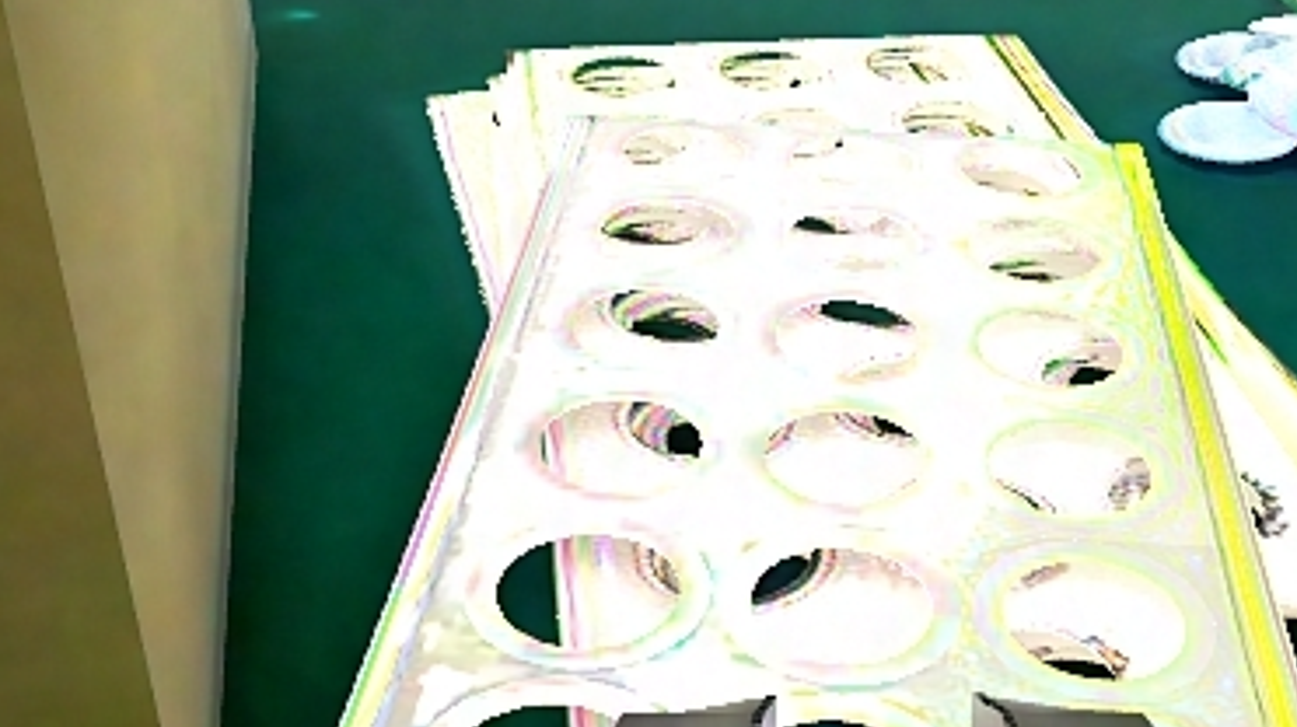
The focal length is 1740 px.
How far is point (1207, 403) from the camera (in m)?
0.284
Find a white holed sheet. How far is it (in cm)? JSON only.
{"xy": [414, 683], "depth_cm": 21.9}
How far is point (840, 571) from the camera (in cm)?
25.0
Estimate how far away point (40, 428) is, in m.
0.159
